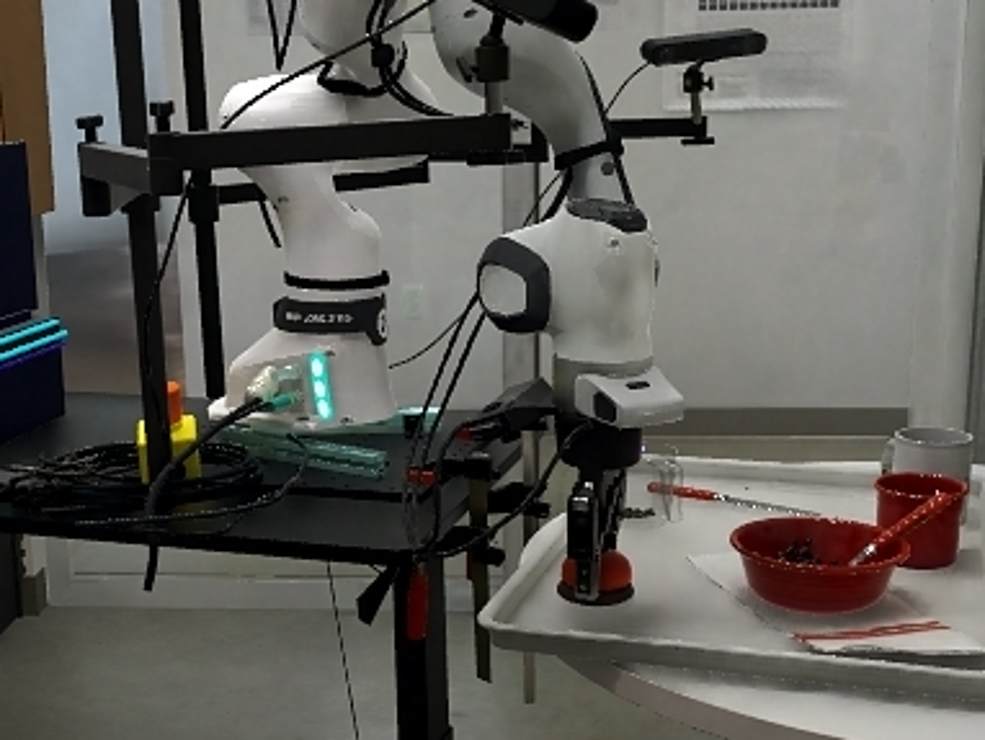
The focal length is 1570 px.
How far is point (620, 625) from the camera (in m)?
1.451
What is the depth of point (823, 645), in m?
1.350
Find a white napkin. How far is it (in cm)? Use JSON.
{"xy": [906, 635], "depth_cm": 138.3}
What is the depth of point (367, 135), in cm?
114.3
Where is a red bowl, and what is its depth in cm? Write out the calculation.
Pixel: (839, 596)
Edges: (742, 564), (896, 564)
Size in the image = 896 − 742 = 154 px
Real size ≈ 13.7 cm
Distance = focal length × real size / size in the image = 1570 × 13.7 / 154 = 139.7 cm
